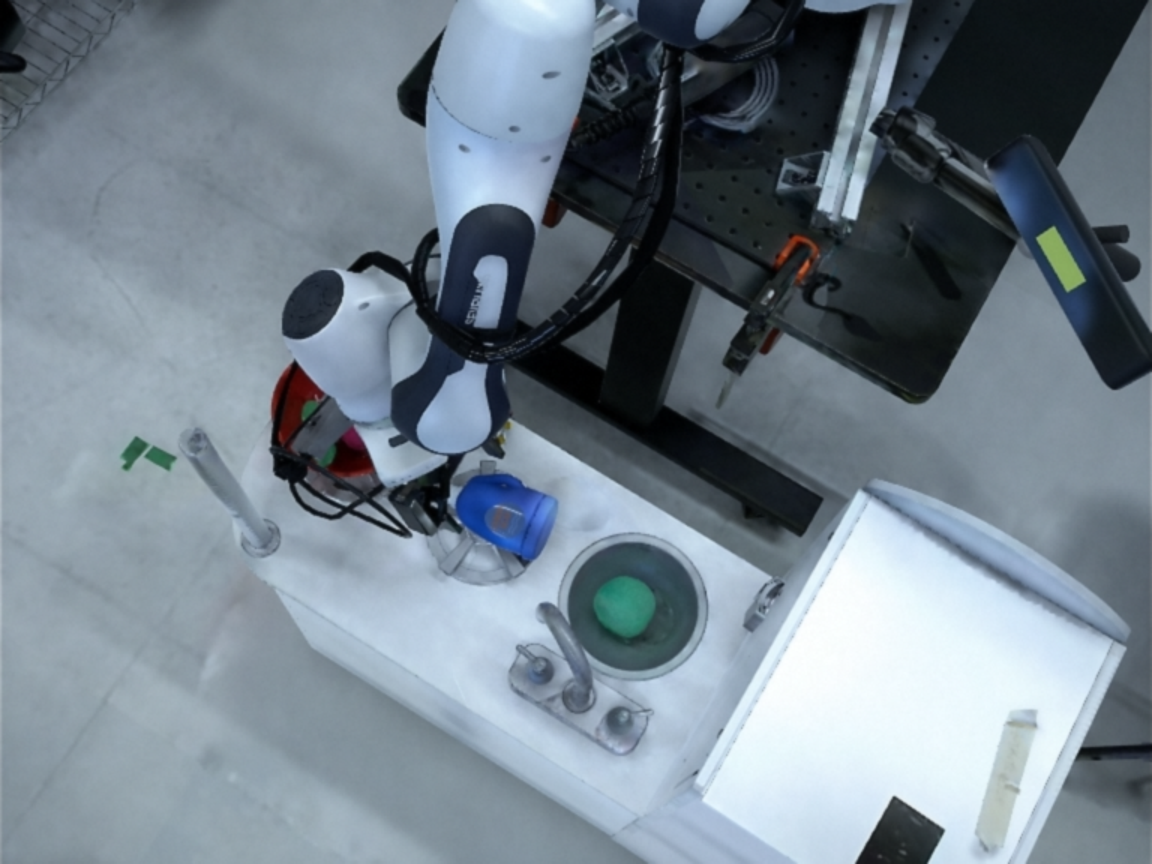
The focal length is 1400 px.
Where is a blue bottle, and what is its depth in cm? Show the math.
Pixel: (524, 528)
Opposite edges: (462, 489), (550, 533)
Size in the image = sqrt((550 - 462)**2 + (533 - 489)**2) = 98 px
Physical size ~ 10.7 cm
Depth = focal length * physical size / size in the image = 1400 * 10.7 / 98 = 152.9 cm
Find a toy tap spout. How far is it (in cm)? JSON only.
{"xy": [546, 615], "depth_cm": 138.2}
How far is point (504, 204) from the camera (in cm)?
103.1
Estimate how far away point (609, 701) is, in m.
1.492
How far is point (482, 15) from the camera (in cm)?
94.5
